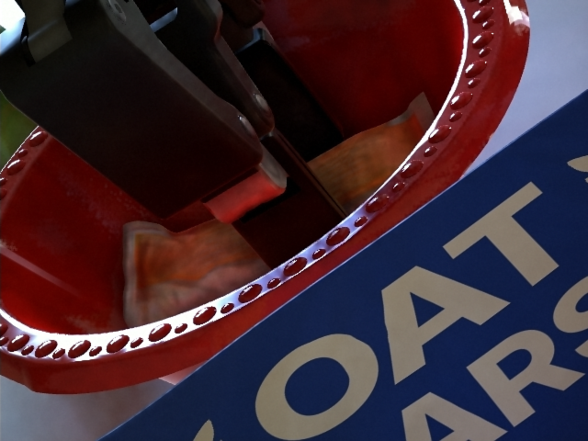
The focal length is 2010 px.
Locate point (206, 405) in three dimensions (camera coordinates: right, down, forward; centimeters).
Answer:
(-1.0, 2.0, 22.3)

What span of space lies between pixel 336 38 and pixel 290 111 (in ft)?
0.078

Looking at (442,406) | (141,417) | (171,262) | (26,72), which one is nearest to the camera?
(442,406)

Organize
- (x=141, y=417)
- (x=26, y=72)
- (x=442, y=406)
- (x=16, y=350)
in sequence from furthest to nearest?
1. (x=16, y=350)
2. (x=26, y=72)
3. (x=141, y=417)
4. (x=442, y=406)

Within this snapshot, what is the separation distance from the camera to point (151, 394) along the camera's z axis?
1.599 ft

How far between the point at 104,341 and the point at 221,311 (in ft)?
0.099

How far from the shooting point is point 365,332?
0.219 m

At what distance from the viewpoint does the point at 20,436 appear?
502mm

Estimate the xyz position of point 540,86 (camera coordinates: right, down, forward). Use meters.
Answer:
(0.062, -0.034, 0.505)

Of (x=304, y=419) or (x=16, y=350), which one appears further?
(x=16, y=350)

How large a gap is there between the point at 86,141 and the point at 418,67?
0.365 ft

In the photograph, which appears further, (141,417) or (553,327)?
(141,417)

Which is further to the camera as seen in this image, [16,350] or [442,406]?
[16,350]

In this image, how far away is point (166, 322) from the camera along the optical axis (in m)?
0.413

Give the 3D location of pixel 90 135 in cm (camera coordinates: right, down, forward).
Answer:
(-4.1, -1.7, 40.3)

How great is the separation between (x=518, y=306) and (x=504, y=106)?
0.690 feet

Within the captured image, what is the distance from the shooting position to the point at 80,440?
48.8 cm

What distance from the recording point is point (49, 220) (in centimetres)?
49.6

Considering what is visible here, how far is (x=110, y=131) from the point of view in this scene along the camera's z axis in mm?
404

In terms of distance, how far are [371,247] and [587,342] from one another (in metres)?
0.034

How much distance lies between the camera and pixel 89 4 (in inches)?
15.20

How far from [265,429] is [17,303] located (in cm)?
25.4

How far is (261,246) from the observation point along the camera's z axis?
0.464m
